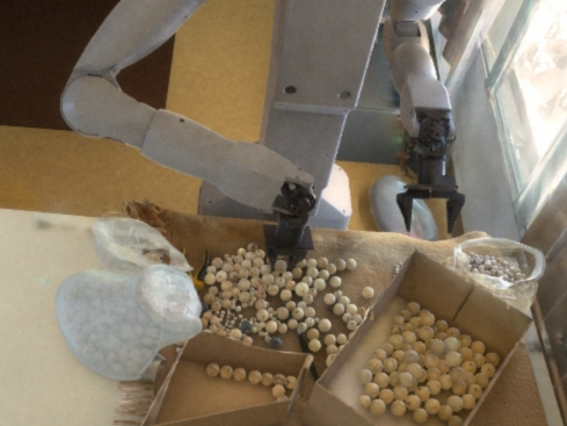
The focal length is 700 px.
- which is nearer, the surface at (116,189) or the cardboard box at (184,401)
Use a full sentence.
- Of the surface at (116,189) and the cardboard box at (184,401), the camera is closer to the cardboard box at (184,401).
- Quick sanity check: the bluish plastic bag at (133,317) more than 3 m out from the camera? Write 1 for yes and 0 for no.
- 0
- Is the clear plastic bag at (126,246) more than 0.7 m from where the picture was taken? Write 1 for yes and 0 for no.
- 1
- For this image, is the surface at (24,96) less than 1 m away from the camera? Write 1 for yes and 0 for no.
- 0
